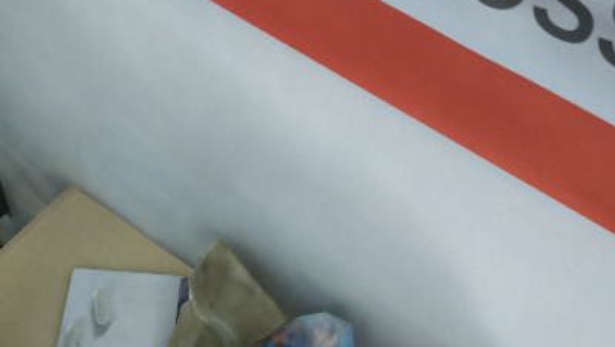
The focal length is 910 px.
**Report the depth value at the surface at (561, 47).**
0.70m

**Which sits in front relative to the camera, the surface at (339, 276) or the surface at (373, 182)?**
the surface at (373, 182)

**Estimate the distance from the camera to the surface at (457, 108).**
0.83m

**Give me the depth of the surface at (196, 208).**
1.36m

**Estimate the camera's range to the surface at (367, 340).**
1.30m

